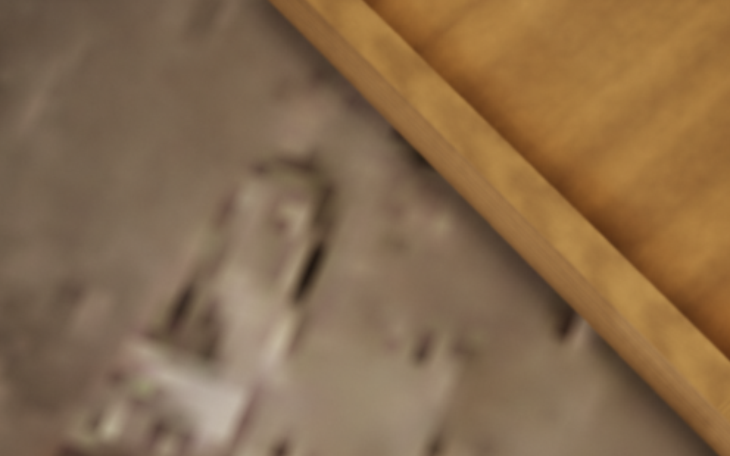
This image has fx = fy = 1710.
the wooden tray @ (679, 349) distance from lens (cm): 31.1
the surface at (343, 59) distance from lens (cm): 35.4
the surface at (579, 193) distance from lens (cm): 34.1
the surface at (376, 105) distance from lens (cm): 35.8
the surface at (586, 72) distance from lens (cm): 35.0
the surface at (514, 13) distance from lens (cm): 35.7
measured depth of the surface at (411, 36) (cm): 35.7
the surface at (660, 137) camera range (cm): 34.4
